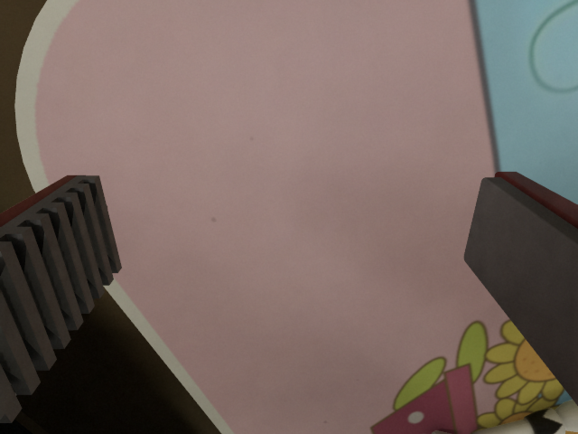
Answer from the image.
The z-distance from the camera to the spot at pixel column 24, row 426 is 29.1 centimetres.
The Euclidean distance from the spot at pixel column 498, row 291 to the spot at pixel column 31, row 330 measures 7.1 centimetres.
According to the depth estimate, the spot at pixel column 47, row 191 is 6.2 centimetres from the camera.
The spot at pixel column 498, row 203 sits 6.3 centimetres from the camera.
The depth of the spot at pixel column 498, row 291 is 6.3 centimetres.
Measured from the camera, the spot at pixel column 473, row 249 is 7.2 centimetres away.
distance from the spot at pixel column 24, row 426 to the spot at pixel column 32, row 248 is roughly 33.7 centimetres
